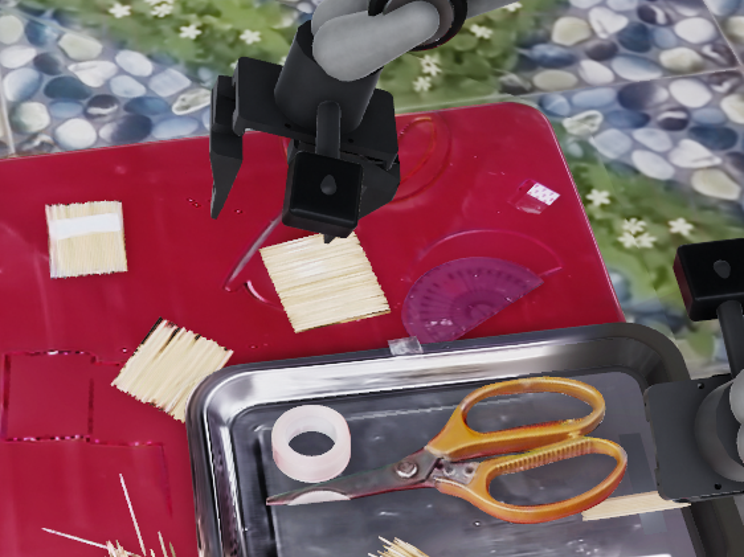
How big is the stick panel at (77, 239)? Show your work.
Actual size ≈ 5.2 cm
Opposite edges: (47, 242), (124, 236)
Size in pixels = √((124 − 47)² + (242 − 236)²) = 77 px
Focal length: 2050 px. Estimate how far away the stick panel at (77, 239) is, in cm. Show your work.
Distance from the camera = focal length × actual size / size in pixels = 2050 × 5.2 / 77 = 138.4 cm
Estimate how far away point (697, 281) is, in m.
1.145
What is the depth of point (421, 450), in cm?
124.9
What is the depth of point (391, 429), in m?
1.272
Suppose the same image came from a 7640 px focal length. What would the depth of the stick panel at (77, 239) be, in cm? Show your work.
Distance from the camera = focal length × actual size / size in pixels = 7640 × 5.2 / 77 = 515.9 cm
